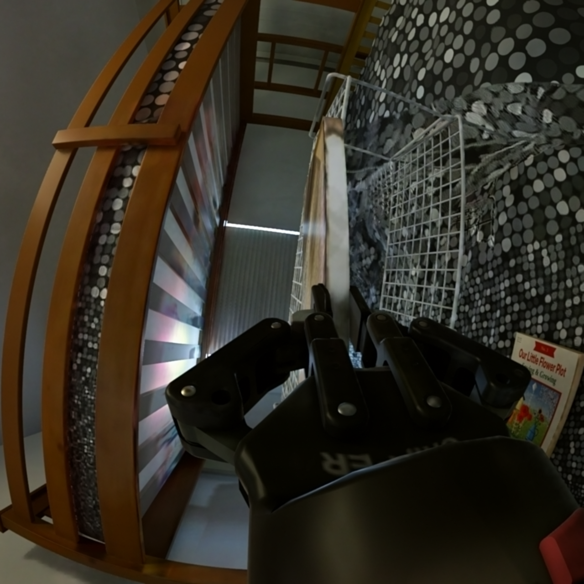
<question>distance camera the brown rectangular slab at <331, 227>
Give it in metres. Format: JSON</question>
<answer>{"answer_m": 0.165}</answer>
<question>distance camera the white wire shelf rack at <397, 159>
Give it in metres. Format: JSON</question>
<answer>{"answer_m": 0.575}</answer>
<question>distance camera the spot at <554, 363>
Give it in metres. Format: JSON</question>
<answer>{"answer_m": 0.285}</answer>
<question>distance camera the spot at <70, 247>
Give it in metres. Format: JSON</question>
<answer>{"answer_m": 0.539}</answer>
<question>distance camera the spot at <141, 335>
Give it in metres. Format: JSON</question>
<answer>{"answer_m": 0.534}</answer>
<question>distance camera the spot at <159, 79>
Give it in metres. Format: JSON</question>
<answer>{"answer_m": 0.688}</answer>
